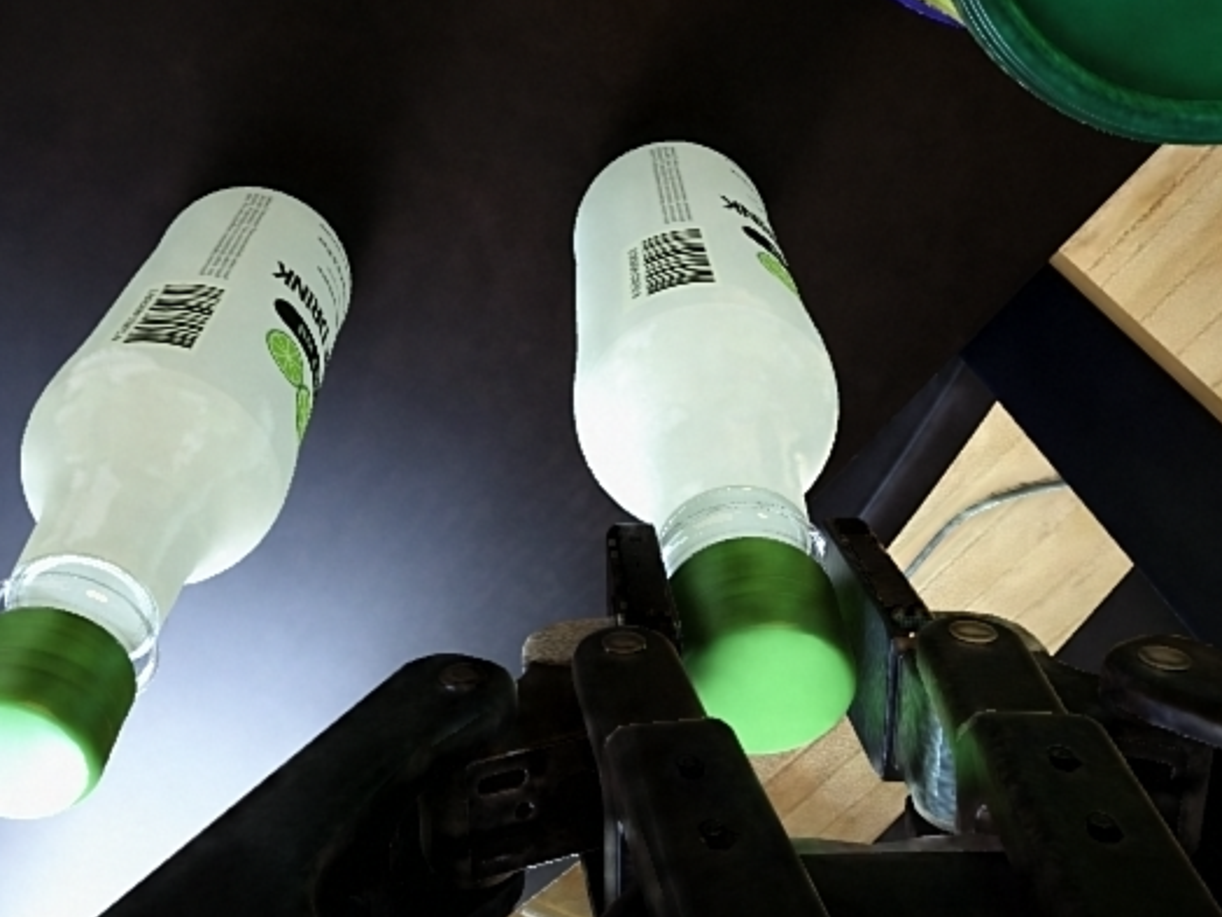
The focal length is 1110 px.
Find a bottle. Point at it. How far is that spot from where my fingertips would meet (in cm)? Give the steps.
Where the fingertips would meet: pixel (734, 579), depth ≈ 17.1 cm
Bottle: pixel (714, 302), depth ≈ 19.4 cm
Forward = object depth - fingertip depth = 19.4 - 17.1 = 2.3 cm
Right of the fingertips ≈ 0.0 cm
Down from the fingertips ≈ -4.4 cm
Distance = √(forward² + right² + down²) = √(2.3² + 0.0² + (-4.4)²) = 5.0 cm
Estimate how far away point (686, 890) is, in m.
0.08
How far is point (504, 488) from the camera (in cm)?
33.2
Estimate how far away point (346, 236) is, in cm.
29.1
